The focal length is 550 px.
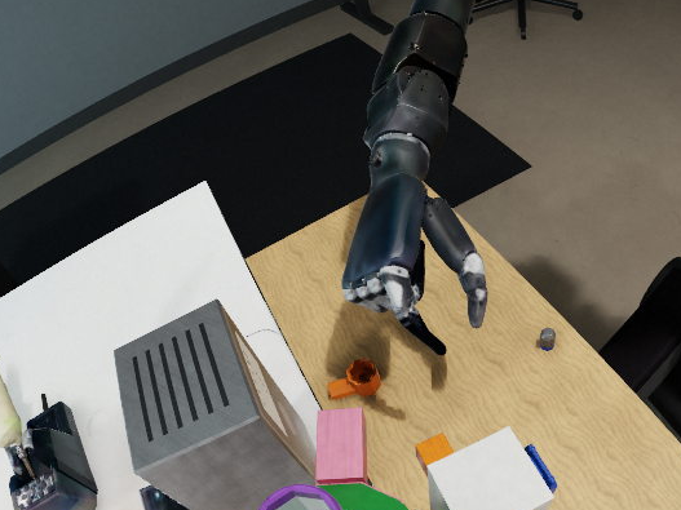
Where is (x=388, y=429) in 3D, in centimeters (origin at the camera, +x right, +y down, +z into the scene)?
(5.0, 18.1, 54.9)

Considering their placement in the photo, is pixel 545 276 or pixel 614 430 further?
pixel 545 276

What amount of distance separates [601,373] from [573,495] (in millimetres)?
135

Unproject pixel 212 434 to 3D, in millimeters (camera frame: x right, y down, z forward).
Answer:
(-83, 117, 339)

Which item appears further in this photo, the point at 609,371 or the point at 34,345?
the point at 34,345

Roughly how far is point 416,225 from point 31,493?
1.606 ft

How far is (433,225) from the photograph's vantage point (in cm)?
44.4

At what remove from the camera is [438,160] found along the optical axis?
78.03 inches

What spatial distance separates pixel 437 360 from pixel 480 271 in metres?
0.179

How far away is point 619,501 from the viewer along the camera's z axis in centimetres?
43.0

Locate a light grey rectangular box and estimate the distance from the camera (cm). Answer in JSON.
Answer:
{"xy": [522, 483], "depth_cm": 16.8}

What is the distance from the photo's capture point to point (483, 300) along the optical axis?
0.435 metres

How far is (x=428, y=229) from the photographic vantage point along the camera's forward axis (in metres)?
0.449

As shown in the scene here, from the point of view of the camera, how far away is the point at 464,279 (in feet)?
1.445

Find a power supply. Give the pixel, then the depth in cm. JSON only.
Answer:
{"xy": [198, 399], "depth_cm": 36.0}

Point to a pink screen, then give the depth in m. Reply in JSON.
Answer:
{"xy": [337, 460], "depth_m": 0.198}

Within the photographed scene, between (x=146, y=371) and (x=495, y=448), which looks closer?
(x=495, y=448)

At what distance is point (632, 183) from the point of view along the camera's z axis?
166.4 cm

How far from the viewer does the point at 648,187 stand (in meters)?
1.634

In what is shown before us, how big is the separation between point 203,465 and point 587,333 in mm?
1263
